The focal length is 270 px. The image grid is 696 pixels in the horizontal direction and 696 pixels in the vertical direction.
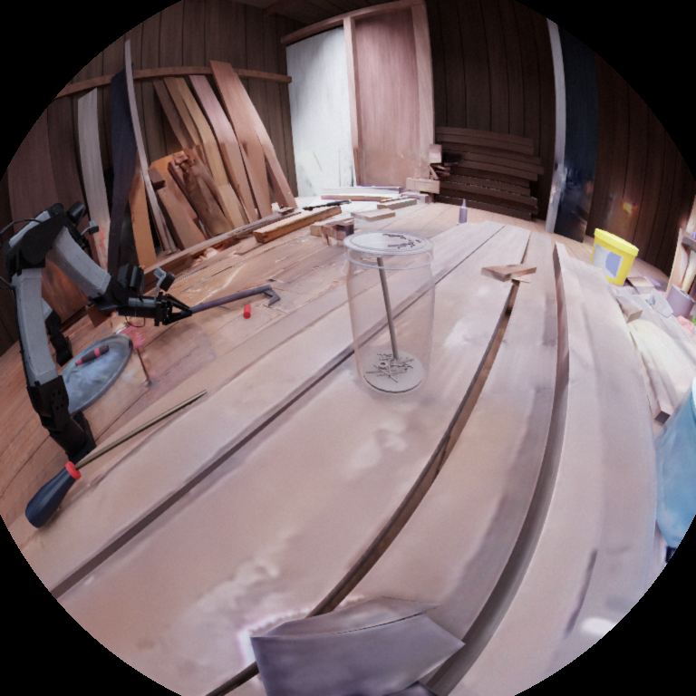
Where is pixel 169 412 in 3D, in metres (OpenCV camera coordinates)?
(-0.206, 0.075, 0.254)

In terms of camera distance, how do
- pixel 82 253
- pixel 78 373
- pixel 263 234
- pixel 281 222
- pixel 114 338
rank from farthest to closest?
pixel 281 222
pixel 263 234
pixel 114 338
pixel 78 373
pixel 82 253

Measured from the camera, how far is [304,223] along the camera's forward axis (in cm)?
137.9

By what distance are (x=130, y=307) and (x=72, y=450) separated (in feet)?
1.193

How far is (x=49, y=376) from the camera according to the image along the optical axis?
24.1 cm

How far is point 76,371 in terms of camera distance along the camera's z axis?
0.503m

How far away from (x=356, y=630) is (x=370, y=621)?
0.011 m

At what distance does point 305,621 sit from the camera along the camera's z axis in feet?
0.348

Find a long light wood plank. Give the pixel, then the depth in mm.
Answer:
(317,215), 1458 mm

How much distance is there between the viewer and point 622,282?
30.76 inches

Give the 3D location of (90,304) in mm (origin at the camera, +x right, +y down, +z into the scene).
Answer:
(-999, -167, 674)

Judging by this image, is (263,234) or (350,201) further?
(350,201)

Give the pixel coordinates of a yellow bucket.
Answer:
(608, 246)

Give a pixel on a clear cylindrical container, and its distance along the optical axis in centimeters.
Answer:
(391,287), 21.2 centimeters

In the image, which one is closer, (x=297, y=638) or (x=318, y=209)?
(x=297, y=638)

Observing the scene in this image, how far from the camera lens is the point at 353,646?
8.8 centimetres

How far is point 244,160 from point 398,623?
2264 millimetres

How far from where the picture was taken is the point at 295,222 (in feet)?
4.324

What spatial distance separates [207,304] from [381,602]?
71.3 cm

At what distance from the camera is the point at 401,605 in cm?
11.4
